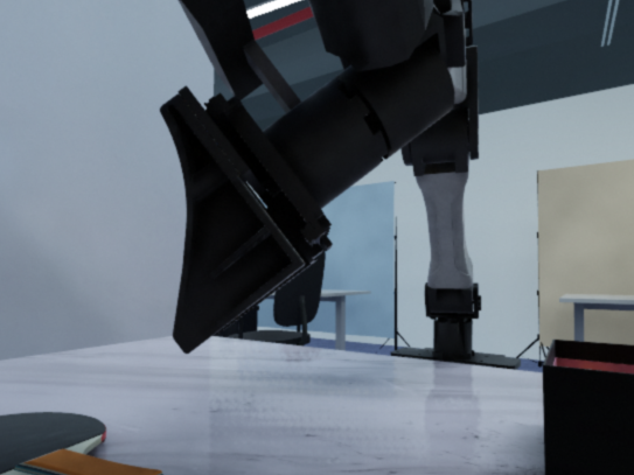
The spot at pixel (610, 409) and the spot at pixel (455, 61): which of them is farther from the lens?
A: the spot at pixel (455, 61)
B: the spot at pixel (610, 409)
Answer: A: the spot at pixel (455, 61)
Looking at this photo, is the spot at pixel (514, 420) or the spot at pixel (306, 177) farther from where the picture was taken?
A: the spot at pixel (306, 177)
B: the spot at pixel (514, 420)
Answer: B: the spot at pixel (514, 420)
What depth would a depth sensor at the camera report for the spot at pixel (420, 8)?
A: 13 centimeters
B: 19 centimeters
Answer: B: 19 centimeters
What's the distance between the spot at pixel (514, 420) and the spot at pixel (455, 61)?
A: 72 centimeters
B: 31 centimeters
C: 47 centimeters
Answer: B: 31 centimeters
